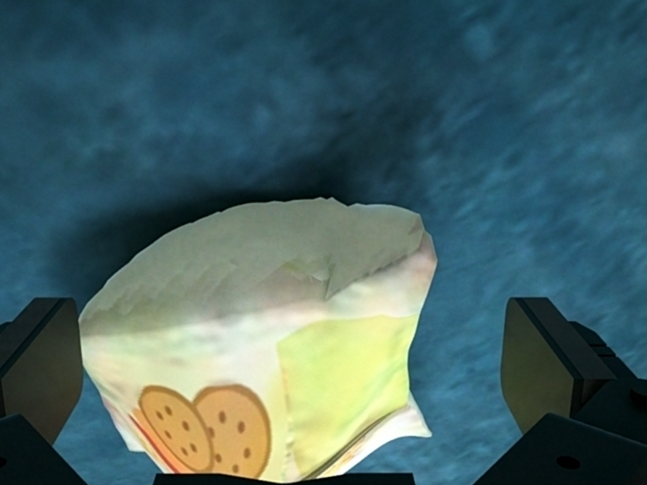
distance camera to pixel (x=409, y=323): 6.3 inches
lens-to-snack bag seen at (x=259, y=365) distance: 6.5 inches
estimated 3D distance, pixel (x=381, y=243) to the snack bag seen at (x=259, y=365): 1.6 inches
pixel (x=63, y=307) / pixel (x=301, y=320) distance: 1.9 inches
